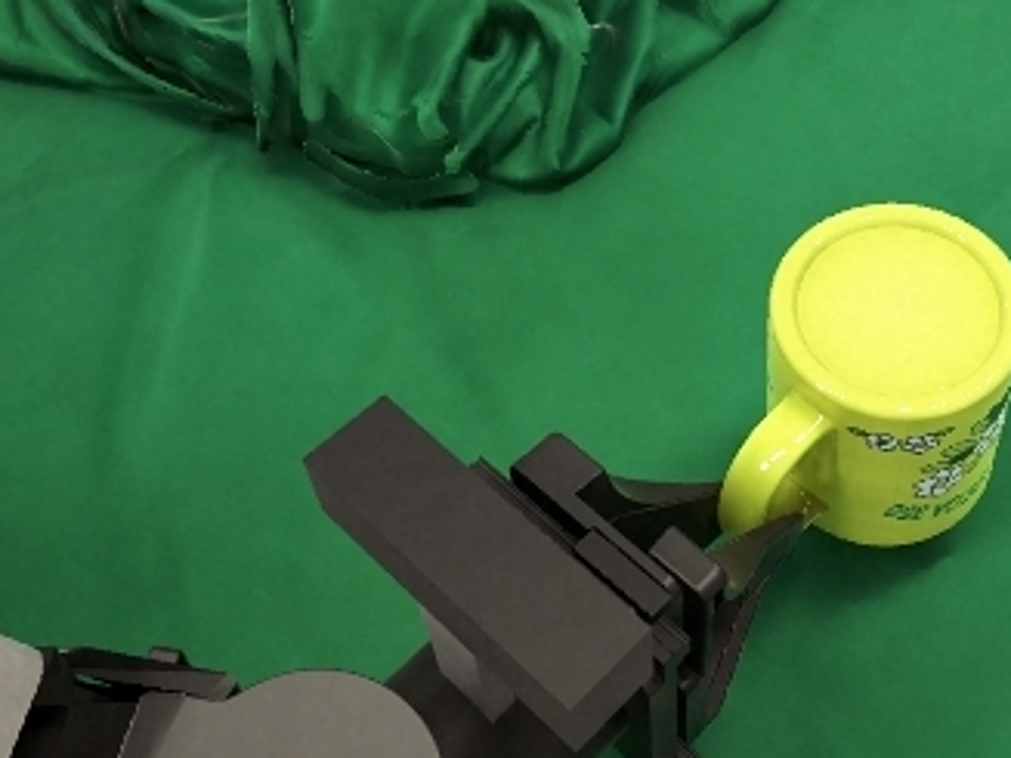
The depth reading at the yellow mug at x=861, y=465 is 45.8 cm.
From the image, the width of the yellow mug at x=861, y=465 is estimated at 8.0 cm.
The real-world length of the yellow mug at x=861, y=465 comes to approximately 12.3 cm.
